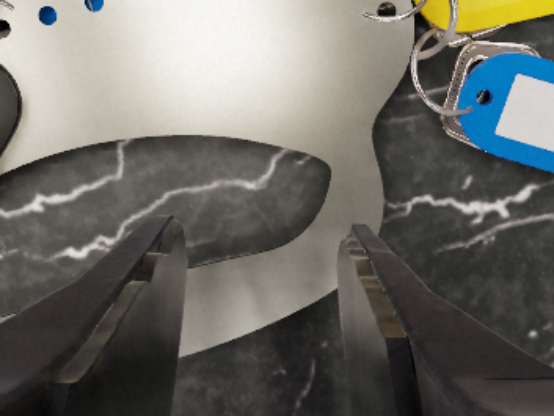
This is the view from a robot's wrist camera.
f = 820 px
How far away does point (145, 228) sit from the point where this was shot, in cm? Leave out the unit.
13.4
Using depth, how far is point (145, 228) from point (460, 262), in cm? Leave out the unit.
7.8
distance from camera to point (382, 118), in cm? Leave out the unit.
17.5
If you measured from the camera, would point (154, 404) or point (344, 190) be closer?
point (154, 404)
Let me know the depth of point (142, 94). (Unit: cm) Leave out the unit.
16.9
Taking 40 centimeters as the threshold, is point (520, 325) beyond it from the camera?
no
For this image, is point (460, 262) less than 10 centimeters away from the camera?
no
